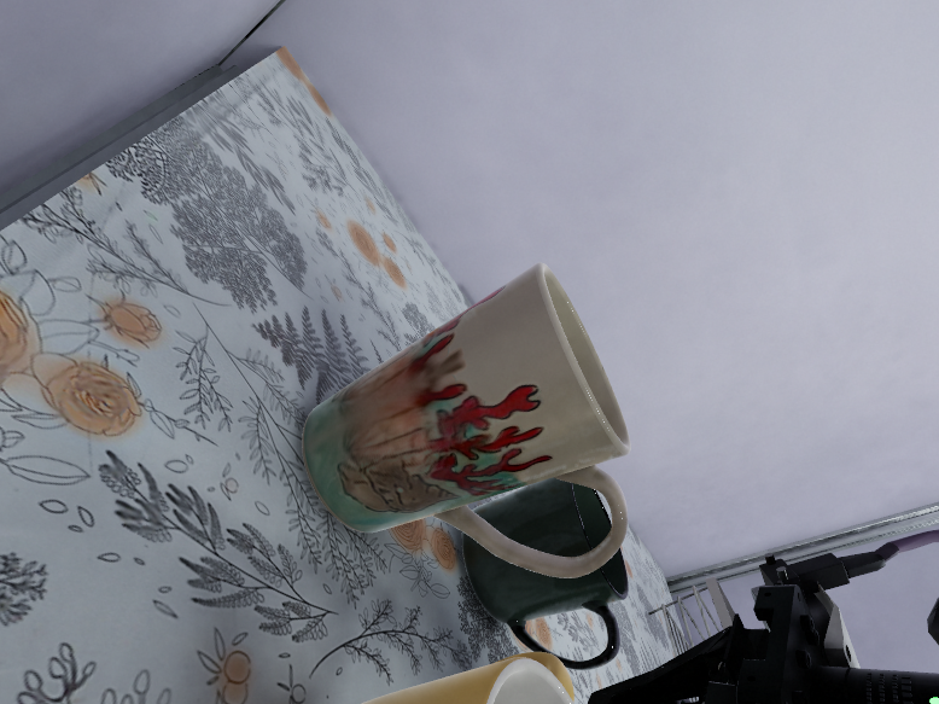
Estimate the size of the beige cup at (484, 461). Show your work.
Physical size ≈ 12.8 cm
Edges: (410, 345), (560, 578)
Apparent size = √((560 - 410)² + (578 - 345)²) = 277 px
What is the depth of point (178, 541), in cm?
17.4
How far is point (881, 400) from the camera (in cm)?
75.4
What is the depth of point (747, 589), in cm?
106.1
